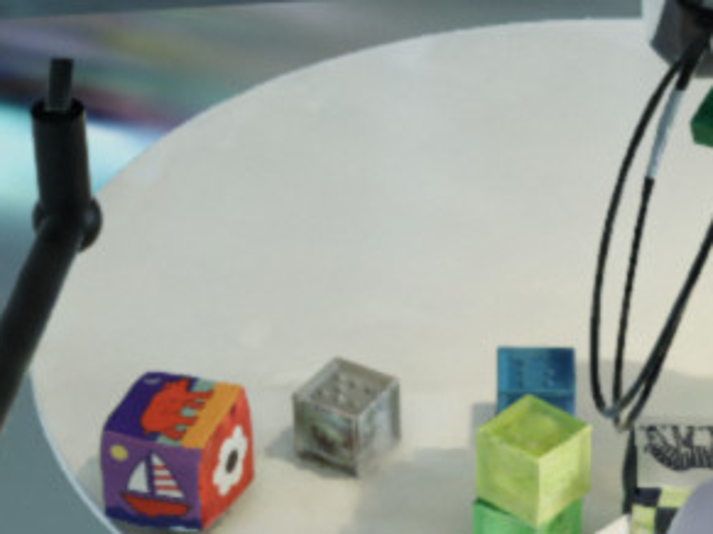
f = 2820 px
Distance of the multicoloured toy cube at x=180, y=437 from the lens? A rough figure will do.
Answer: 6 feet
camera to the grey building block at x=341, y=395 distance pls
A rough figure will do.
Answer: 6 feet
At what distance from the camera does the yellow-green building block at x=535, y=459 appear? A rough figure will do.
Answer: 6 feet
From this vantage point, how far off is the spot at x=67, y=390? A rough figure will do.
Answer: 7 feet
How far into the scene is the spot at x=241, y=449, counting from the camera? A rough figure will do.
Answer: 6 feet
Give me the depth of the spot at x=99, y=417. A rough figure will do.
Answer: 7 feet
